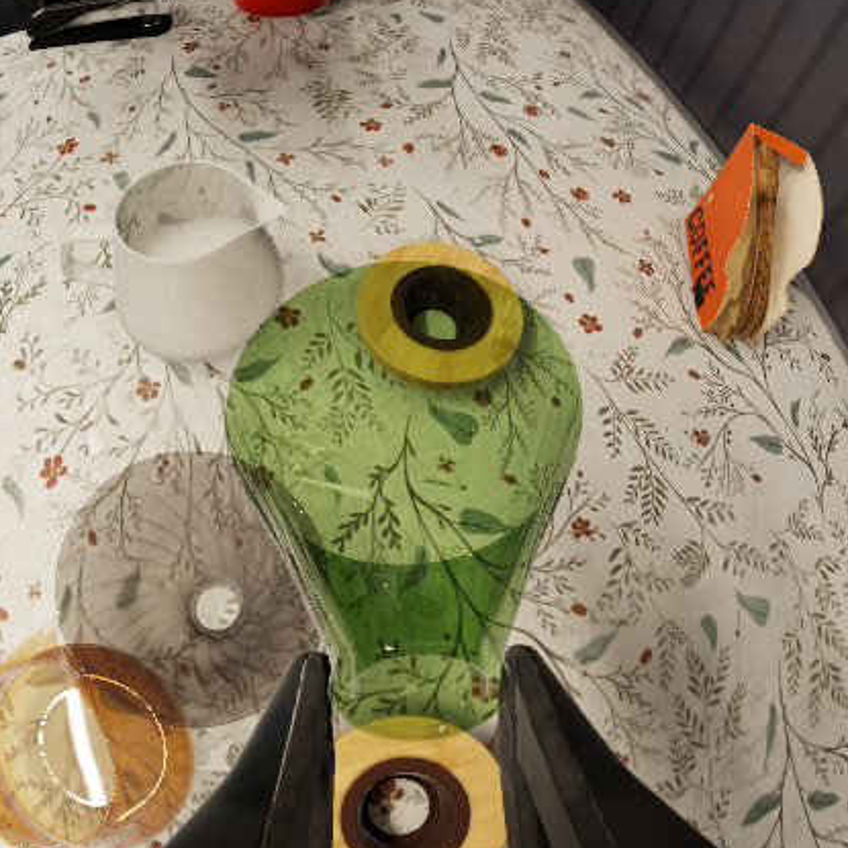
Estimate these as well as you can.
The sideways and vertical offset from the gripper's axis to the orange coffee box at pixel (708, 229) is 0.24 m to the right and 0.00 m up.
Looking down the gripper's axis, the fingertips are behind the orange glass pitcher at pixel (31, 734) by 0.07 m.
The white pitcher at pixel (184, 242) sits 0.35 m from the gripper's fingertips.
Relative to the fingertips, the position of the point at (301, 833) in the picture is lower.
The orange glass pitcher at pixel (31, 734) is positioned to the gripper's left.
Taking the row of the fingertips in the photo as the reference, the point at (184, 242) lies above it.
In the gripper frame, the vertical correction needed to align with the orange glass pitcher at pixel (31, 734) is 0.18 m down.
